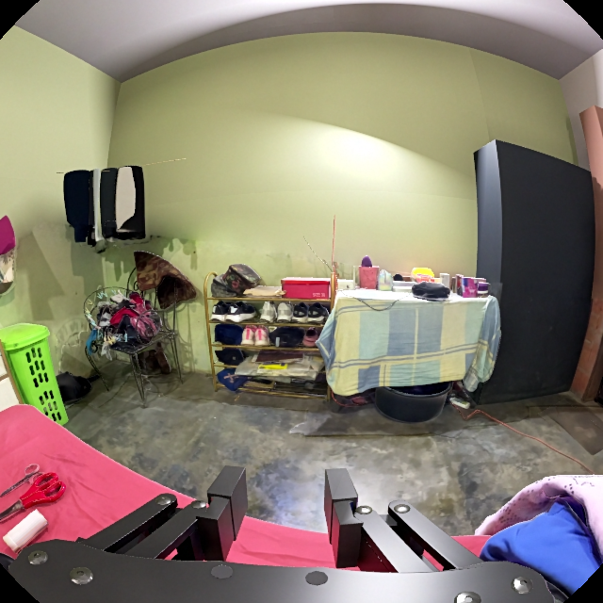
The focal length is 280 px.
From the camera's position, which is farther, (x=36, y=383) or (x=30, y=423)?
(x=36, y=383)

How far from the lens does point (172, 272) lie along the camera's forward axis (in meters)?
1.824

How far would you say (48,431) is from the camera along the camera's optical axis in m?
0.292

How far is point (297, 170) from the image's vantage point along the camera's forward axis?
1.793 m

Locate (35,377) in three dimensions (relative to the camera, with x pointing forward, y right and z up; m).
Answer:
(1.044, -1.582, -0.451)

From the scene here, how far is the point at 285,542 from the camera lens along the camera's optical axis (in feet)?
0.607

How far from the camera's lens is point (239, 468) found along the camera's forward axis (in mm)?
81

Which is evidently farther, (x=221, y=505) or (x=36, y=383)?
(x=36, y=383)

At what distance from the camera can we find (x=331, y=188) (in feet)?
5.868

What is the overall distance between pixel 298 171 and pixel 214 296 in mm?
1038

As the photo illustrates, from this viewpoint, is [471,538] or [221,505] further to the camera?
[471,538]

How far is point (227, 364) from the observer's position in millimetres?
1885

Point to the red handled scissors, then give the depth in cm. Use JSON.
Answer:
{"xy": [54, 485], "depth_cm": 18.5}

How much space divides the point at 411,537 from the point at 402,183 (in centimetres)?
199.9

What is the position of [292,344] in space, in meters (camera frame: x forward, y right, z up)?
(1.736, -0.057, -0.273)

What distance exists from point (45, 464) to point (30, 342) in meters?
1.429

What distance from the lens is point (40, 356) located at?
1106 mm

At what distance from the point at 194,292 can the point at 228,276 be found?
1.209 feet
